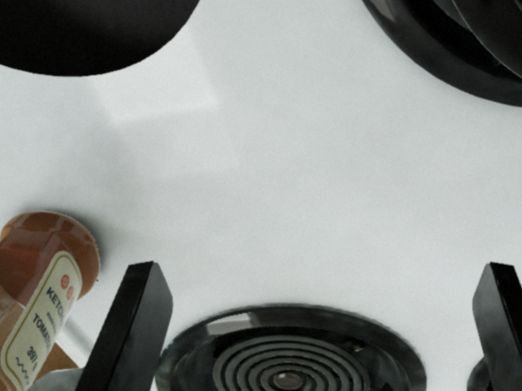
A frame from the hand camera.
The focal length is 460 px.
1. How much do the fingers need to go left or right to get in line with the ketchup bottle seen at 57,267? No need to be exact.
left: 0.16 meters
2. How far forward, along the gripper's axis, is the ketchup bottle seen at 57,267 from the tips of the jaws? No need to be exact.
0.08 meters
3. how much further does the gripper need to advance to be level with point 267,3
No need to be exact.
0.13 meters
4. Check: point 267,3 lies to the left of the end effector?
yes
